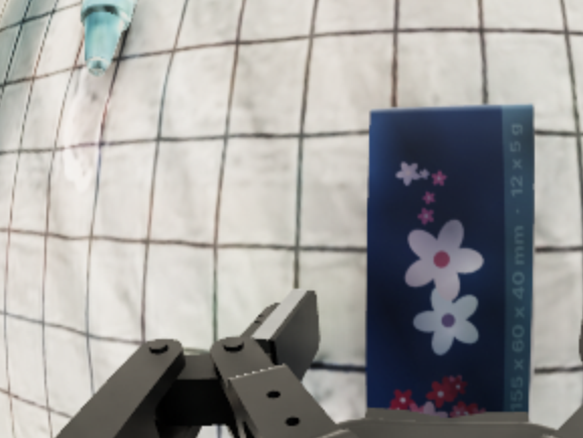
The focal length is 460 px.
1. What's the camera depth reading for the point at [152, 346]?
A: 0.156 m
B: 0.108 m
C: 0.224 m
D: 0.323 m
B
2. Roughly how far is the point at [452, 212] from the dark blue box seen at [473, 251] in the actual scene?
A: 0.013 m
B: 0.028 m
A
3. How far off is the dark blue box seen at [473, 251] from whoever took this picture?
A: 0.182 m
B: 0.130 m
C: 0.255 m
B
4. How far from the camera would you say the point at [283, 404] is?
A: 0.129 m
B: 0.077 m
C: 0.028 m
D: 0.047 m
B
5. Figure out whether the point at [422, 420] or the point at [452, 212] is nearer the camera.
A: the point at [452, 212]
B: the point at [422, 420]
B
